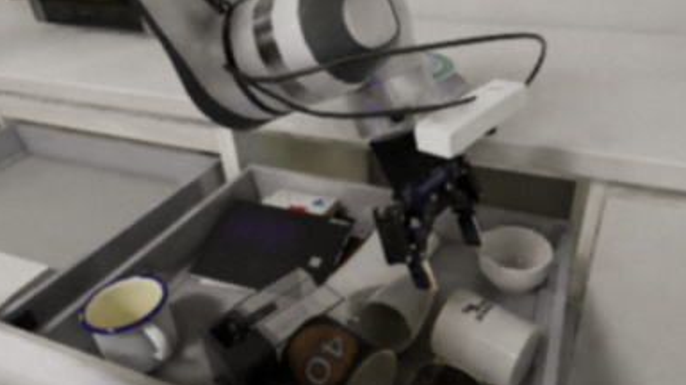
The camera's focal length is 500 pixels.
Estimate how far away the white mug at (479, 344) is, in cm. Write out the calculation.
True span ≈ 11.8 cm
Opposite edges: (436, 322), (528, 370)
Apparent span = √((528 − 436)² + (370 − 322)²) = 104 px
Depth = focal length × true span / apparent span = 500 × 11.8 / 104 = 56.7 cm
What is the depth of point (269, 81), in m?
0.354
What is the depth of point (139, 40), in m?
1.112
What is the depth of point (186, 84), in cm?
41.5
